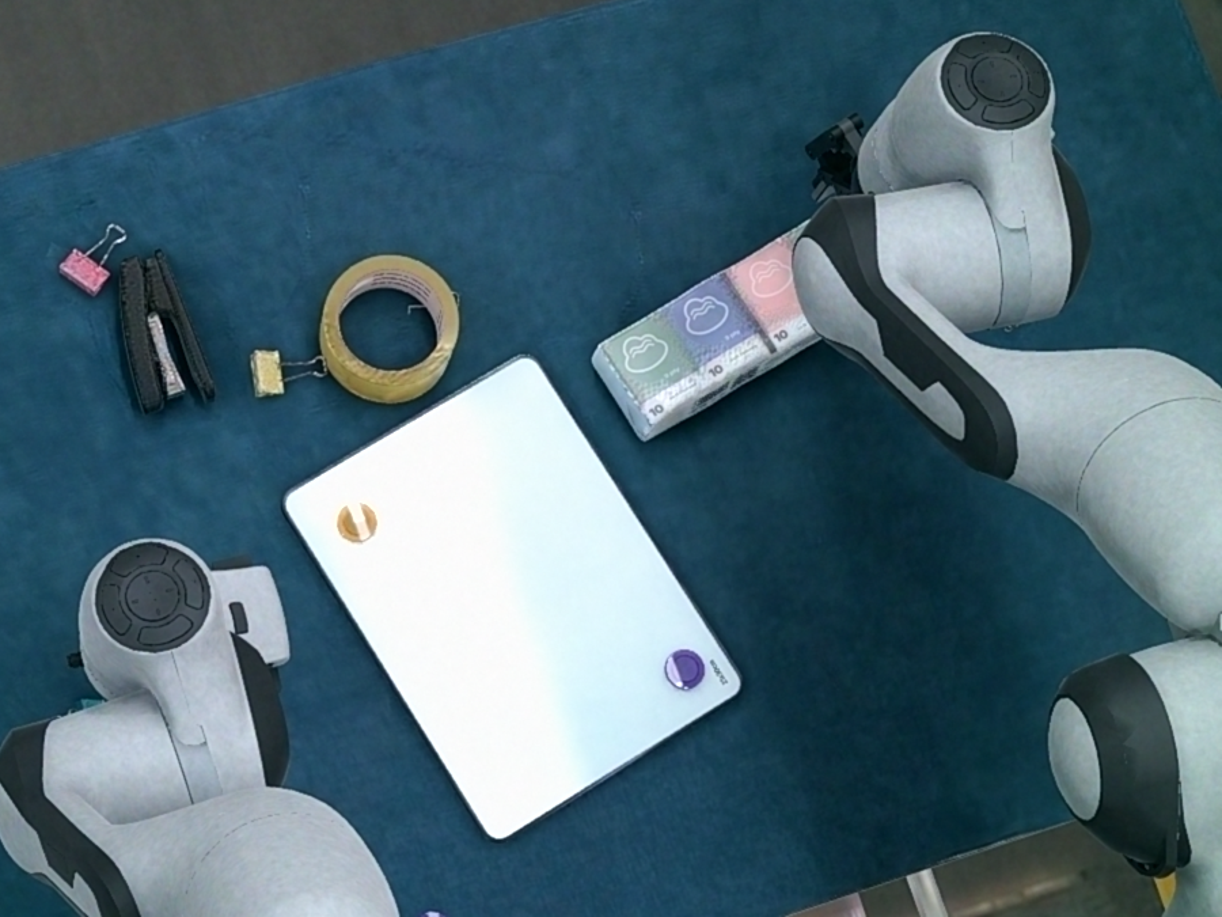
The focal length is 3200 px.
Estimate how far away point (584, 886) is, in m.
2.294
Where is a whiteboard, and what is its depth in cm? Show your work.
Location: (498, 510)
Edge pixels: (404, 422), (621, 770)
Apparent span = sqrt((621 - 404)^2 + (770 - 422)^2) = 410 px
Physical span: about 30.0 cm
Depth = focal length * physical span / apparent span = 3200 * 30.0 / 410 = 234.1 cm
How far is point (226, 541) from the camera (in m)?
2.333
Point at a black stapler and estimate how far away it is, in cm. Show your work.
Location: (141, 334)
Edge pixels: (131, 257), (177, 395)
Apparent span = sqrt((177 - 131)^2 + (395 - 257)^2) = 145 px
Physical span: about 10.9 cm
Depth = focal length * physical span / apparent span = 3200 * 10.9 / 145 = 240.6 cm
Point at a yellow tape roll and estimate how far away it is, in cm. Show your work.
Location: (443, 307)
Edge pixels: (365, 397), (411, 259)
Apparent span = sqrt((411 - 365)^2 + (397 - 259)^2) = 145 px
Physical span: about 10.7 cm
Depth = focal length * physical span / apparent span = 3200 * 10.7 / 145 = 236.1 cm
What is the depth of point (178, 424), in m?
2.351
